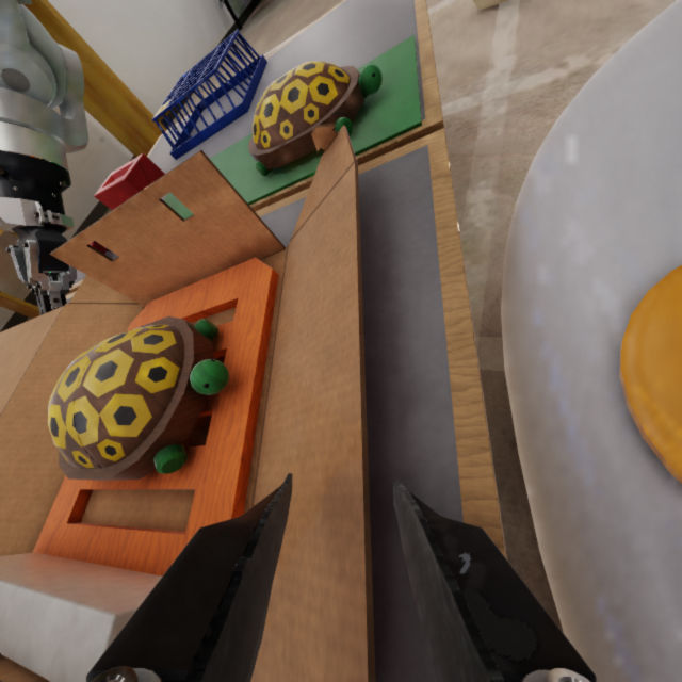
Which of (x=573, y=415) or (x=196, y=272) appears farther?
(x=196, y=272)

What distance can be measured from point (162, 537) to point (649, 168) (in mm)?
274

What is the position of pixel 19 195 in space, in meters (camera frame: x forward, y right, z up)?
(0.290, -0.326, 0.148)

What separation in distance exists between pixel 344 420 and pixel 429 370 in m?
0.051

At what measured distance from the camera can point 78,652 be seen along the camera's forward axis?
0.303 feet

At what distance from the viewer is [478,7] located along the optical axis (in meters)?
0.728

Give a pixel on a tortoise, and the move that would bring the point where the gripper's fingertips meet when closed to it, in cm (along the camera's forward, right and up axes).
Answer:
[166,385], offset (6.5, -9.7, 2.3)

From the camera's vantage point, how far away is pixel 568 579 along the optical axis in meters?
0.108

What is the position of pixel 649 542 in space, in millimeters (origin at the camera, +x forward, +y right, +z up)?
(80, 86, -56)

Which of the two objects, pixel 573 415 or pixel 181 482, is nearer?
pixel 573 415

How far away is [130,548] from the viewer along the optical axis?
154 millimetres

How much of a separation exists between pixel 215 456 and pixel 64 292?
0.333 m

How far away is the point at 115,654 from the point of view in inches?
1.33

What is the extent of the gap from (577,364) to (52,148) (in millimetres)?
484

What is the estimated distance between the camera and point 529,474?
0.148 metres

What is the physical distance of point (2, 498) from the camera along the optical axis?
0.214 meters

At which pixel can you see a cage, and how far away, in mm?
[195,80], 452 mm

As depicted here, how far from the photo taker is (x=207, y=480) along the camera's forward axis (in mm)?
150

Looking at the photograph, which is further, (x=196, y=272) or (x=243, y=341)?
(x=196, y=272)
